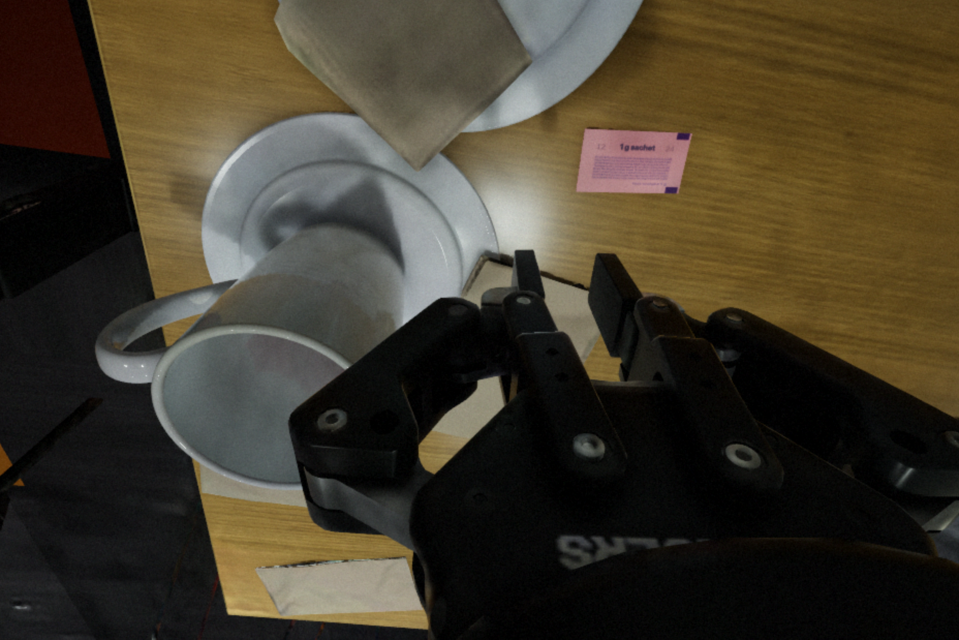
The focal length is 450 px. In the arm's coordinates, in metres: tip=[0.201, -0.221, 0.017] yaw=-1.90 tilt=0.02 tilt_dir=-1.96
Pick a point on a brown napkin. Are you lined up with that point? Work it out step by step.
Brown napkin: pixel (403, 67)
Spot straight below the gripper: (528, 190)
Offset right in the picture ≈ -0.070 m
Offset up in the picture ≈ 0.063 m
Picture right, in the arm's axes = (cos(yaw), sin(yaw)) = (cos(-1.90), sin(-1.90)) = (-0.323, -0.946)
Picture up, in the arm's axes = (-sin(yaw), cos(yaw)) = (0.946, -0.323)
Move = offset right × picture right + offset up × picture up = -0.070 × (-0.323, -0.946) + 0.063 × (0.946, -0.323) = (0.082, 0.046) m
Target = tip + move = (0.201, -0.221) + (0.082, 0.046) = (0.283, -0.175) m
Length of the move = √(0.082² + 0.046²) = 0.094 m
Lined up (within 0.02 m)? 0.094 ≥ 0.02, so no
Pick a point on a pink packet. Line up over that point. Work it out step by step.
Pink packet: pixel (638, 164)
Spot straight below the gripper: (528, 190)
Offset right in the picture ≈ 0.061 m
Offset up in the picture ≈ 0.017 m
Picture right, in the arm's axes = (cos(yaw), sin(yaw)) = (cos(-1.90), sin(-1.90)) = (-0.323, -0.946)
Picture up, in the arm's axes = (-sin(yaw), cos(yaw)) = (0.946, -0.323)
Move = offset right × picture right + offset up × picture up = 0.061 × (-0.323, -0.946) + 0.017 × (0.946, -0.323) = (-0.004, -0.063) m
Target = tip + move = (0.201, -0.221) + (-0.004, -0.063) = (0.197, -0.284) m
Length of the move = √((-0.004)² + (-0.063)²) = 0.063 m
Lined up to begin with (within 0.02 m)? 0.063 ≥ 0.02, so no
